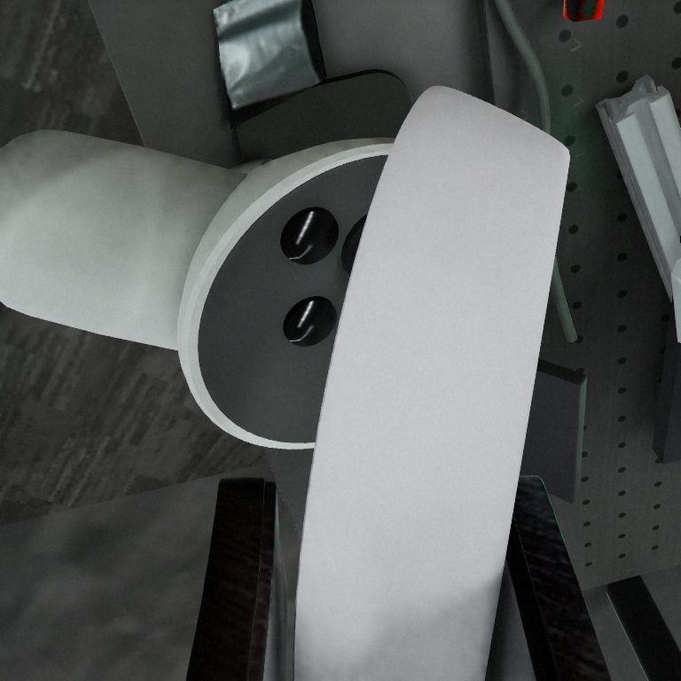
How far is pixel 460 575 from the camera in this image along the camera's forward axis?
0.259 ft

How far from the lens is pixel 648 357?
1.535ft

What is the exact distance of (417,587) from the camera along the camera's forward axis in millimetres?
79

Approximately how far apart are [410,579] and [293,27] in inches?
11.72

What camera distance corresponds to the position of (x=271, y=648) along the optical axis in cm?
7.8

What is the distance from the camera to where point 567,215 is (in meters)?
0.397

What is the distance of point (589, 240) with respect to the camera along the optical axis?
0.409m

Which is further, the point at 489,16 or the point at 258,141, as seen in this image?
the point at 258,141

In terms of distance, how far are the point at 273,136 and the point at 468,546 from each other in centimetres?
30.5

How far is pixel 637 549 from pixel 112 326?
1.768 ft

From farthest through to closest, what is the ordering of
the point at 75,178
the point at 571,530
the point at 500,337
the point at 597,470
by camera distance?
the point at 571,530
the point at 597,470
the point at 75,178
the point at 500,337

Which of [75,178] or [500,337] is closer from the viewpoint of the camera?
[500,337]

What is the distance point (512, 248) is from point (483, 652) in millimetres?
43

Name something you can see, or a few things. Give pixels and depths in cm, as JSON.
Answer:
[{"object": "controller", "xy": [313, 313], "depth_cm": 13.8}, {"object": "small silvery packet", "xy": [280, 65], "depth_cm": 33.8}]

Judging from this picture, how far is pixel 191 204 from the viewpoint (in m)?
0.139

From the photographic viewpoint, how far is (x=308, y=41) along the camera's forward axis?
0.335m

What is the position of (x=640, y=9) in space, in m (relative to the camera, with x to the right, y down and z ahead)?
(0.129, -0.142, 0.338)

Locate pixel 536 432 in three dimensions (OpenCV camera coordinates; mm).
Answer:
(70, 33, 282)
